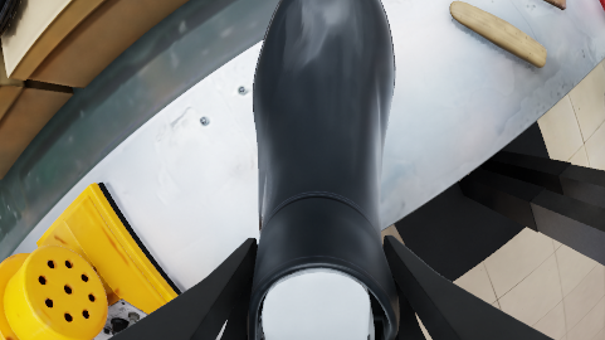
vertical aim offset for the yellow machine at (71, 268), gripper frame = 9.4 cm down
vertical aim offset for the light wooden stick at (520, 47), gripper frame = 6.8 cm up
TCP to the yellow machine along tool axis = 4.0 cm
the light wooden stick at (520, 47) lateral side vs the fingertips = right
fingertip-to-yellow machine lateral offset = 21.6 cm left
